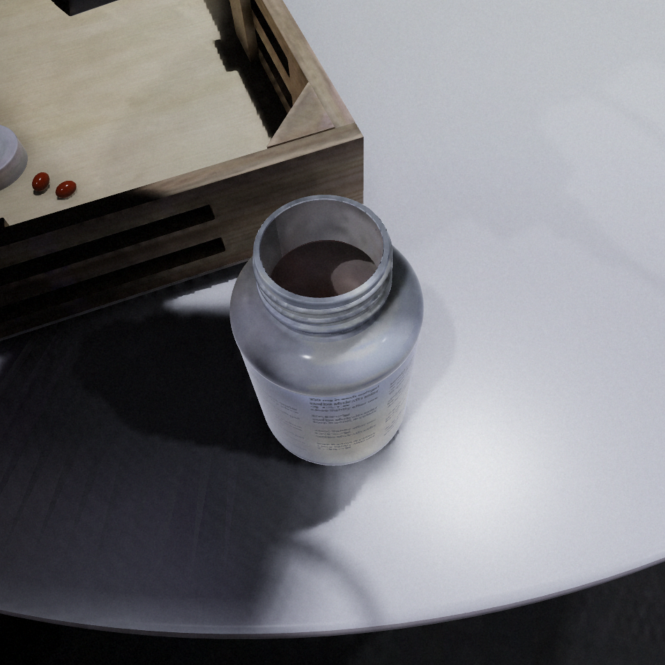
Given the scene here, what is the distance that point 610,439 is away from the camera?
221mm

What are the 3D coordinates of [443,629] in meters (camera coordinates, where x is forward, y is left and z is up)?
(1.124, -0.210, -0.563)

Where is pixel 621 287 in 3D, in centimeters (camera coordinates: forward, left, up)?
(25.4, -12.3, 1.9)

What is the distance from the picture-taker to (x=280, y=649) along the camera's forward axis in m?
1.124

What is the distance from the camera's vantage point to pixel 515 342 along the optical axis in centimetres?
24.3

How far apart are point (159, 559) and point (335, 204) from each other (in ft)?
0.447

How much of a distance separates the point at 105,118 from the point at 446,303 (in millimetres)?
206

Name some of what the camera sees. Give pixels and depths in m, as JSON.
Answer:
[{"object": "white bottle", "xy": [311, 262], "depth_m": 0.199}]

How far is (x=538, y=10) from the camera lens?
1.158 feet

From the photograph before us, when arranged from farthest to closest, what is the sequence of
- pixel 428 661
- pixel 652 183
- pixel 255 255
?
pixel 428 661 → pixel 652 183 → pixel 255 255

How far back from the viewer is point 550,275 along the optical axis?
0.259 metres

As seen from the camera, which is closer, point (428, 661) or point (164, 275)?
point (164, 275)

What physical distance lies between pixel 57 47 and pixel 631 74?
0.322 m

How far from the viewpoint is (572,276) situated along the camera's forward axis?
25.8cm

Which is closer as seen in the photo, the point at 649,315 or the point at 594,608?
the point at 649,315

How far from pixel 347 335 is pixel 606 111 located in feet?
0.769

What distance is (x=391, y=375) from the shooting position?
0.543 feet

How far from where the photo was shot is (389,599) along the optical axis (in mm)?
197
